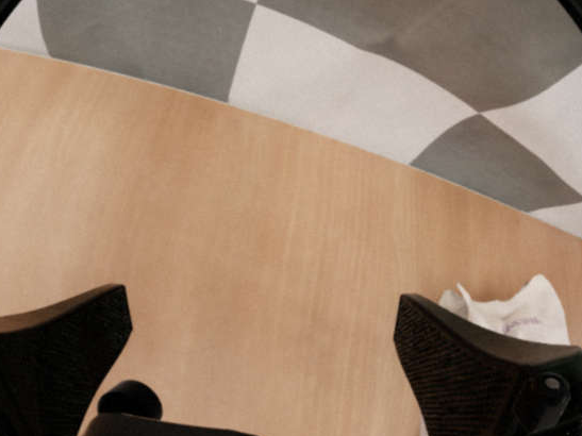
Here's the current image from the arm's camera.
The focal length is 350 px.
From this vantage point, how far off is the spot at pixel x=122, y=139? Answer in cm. 20.8 centimetres
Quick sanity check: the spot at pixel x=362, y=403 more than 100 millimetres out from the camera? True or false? True
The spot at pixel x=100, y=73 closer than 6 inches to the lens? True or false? False
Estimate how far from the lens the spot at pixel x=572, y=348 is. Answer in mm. 53 millimetres
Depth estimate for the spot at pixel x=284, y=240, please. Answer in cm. 22.1 centimetres
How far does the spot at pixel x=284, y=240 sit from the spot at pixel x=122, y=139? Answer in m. 0.127 metres
